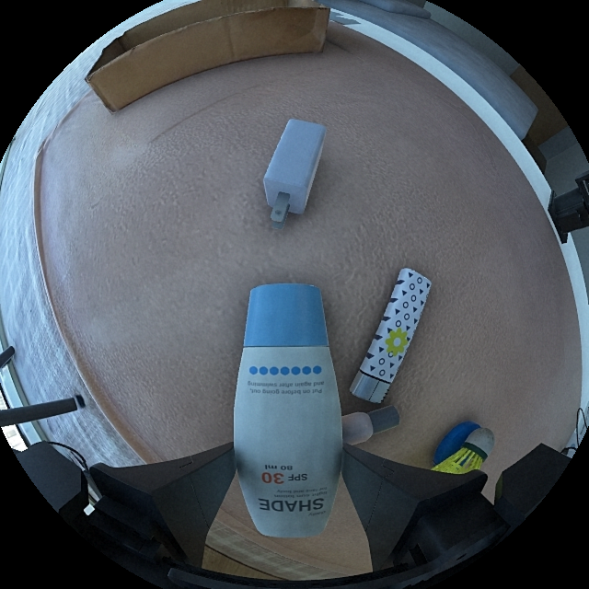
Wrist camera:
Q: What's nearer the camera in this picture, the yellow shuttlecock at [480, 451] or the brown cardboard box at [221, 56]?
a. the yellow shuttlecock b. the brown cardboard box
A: a. the yellow shuttlecock
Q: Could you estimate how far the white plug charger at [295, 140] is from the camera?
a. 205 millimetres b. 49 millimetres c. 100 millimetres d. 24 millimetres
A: c. 100 millimetres
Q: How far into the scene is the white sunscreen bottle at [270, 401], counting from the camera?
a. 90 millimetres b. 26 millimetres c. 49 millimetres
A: a. 90 millimetres
